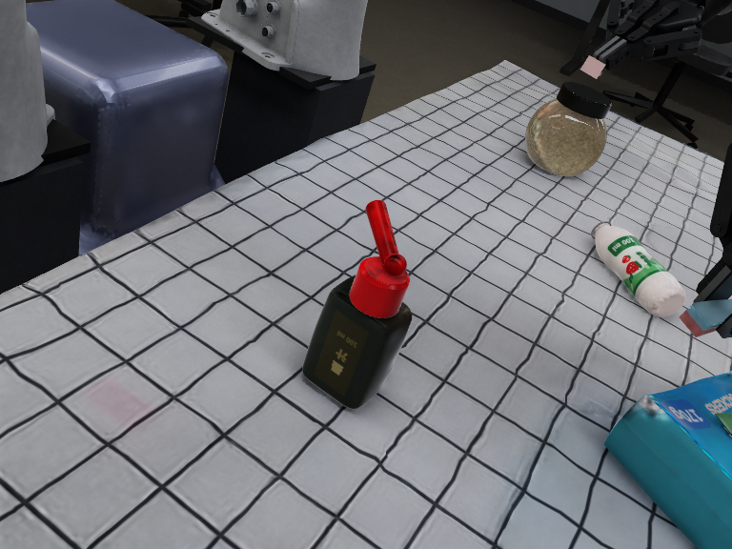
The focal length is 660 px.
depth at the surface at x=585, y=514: 40 cm
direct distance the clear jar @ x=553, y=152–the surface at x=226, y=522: 61 cm
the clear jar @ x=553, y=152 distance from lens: 79 cm
